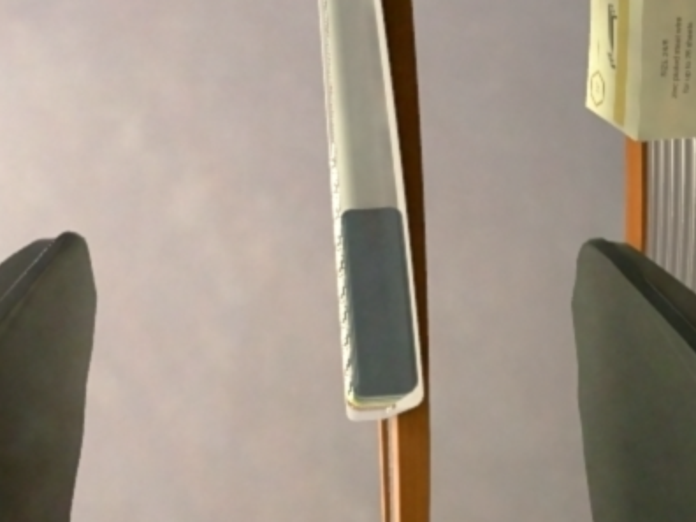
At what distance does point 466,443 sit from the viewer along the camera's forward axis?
1.519ft

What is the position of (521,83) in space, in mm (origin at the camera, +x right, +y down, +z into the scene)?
(148, -147, 533)

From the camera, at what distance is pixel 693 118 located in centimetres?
23.4

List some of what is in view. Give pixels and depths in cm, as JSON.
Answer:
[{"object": "pale box", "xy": [654, 95], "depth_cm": 22.9}]

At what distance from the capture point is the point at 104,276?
0.49 metres

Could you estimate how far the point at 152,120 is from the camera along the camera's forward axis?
52.3cm

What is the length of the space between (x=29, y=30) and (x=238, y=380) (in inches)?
15.00

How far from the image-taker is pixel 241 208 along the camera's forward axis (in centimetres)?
50.5

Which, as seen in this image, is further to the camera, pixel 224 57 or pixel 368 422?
pixel 224 57

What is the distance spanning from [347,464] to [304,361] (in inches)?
3.20

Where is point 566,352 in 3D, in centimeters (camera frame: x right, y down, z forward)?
(16.4, 7.1, 47.8)

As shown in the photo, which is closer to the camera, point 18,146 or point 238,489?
point 238,489

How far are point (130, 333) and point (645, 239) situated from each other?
36.3 centimetres

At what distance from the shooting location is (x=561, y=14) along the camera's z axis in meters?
0.55

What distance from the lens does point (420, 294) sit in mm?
174

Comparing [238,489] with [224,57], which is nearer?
[238,489]

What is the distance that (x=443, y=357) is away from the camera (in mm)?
478

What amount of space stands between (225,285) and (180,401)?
9.4 centimetres
